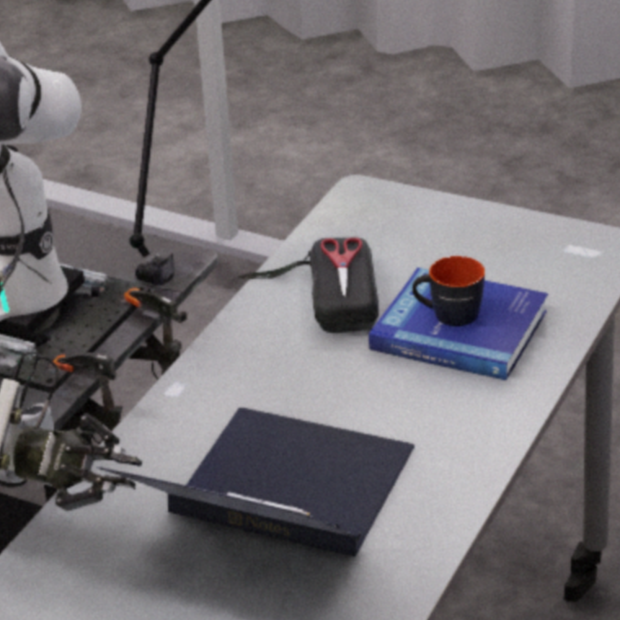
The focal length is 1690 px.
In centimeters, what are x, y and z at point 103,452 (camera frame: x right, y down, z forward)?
(-27.8, 19.2, 226.4)

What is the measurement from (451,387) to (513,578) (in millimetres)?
846

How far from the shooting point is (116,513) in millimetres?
2462

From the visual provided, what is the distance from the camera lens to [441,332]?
8.999 feet

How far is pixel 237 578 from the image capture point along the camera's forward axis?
233.8cm

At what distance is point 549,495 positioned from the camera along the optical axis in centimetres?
359.3

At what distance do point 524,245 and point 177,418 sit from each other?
0.75 meters

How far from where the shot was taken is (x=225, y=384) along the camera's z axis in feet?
8.89

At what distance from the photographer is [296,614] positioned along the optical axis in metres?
2.27

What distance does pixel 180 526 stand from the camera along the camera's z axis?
2.43 meters

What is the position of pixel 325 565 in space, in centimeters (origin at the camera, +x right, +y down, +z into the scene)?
(2.2, 35.7, 235.2)

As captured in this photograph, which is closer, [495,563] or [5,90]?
[5,90]

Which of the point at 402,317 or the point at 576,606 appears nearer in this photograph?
the point at 402,317

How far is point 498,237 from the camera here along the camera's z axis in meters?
3.03

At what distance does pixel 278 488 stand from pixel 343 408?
216 mm

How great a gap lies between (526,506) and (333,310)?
0.98 m

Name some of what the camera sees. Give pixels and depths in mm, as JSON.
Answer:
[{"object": "black zippered case", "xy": [330, 297], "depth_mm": 2800}, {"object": "dark blue binder", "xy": [340, 509], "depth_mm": 2441}]

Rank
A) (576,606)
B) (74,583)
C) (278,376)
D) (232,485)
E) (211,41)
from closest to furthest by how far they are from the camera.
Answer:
(74,583), (232,485), (278,376), (576,606), (211,41)
